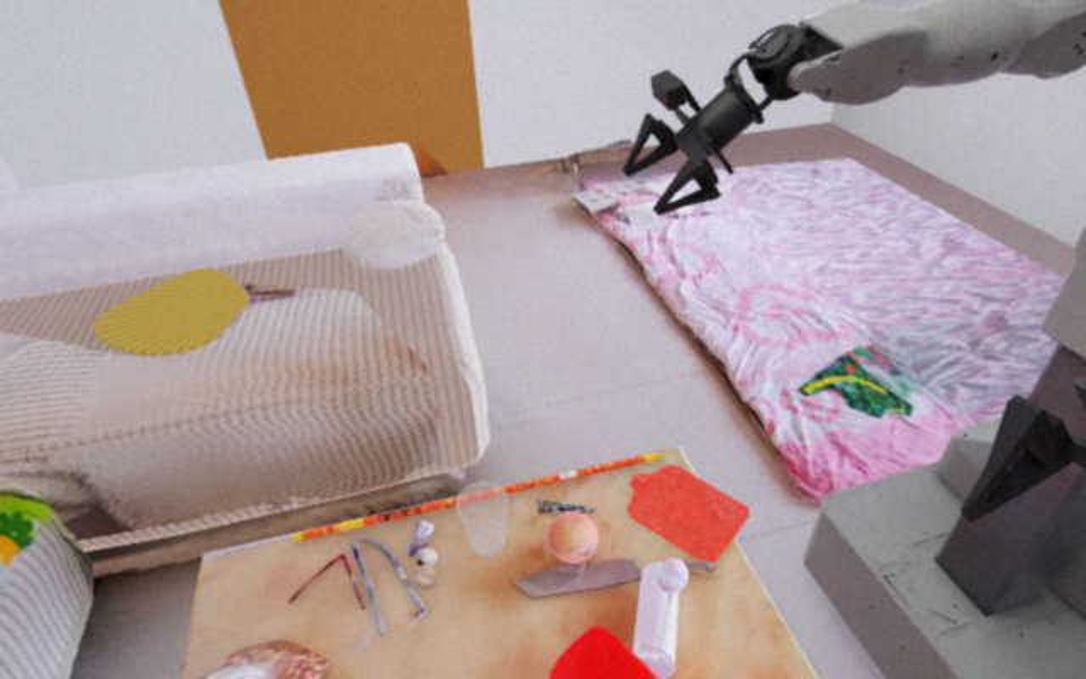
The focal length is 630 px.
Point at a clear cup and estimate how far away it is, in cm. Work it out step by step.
Pixel: (489, 508)
Opposite edges: (481, 482), (481, 556)
Size in pixels = 556 - 482 = 74 px
True size ~ 11.0 cm
Depth = focal length * true size / size in pixels = 630 * 11.0 / 74 = 93.6 cm
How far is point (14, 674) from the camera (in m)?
1.056
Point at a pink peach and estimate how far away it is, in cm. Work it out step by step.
Pixel: (572, 530)
Opposite edges: (573, 511), (573, 563)
Size in pixels = 563 - 511 = 52 px
True size ~ 7.2 cm
Depth = focal length * true size / size in pixels = 630 * 7.2 / 52 = 87.2 cm
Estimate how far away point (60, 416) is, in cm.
129.1
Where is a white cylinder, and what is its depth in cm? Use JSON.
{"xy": [659, 620], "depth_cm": 81.4}
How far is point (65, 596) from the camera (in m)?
1.234
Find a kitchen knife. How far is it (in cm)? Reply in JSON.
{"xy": [581, 572], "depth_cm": 92.1}
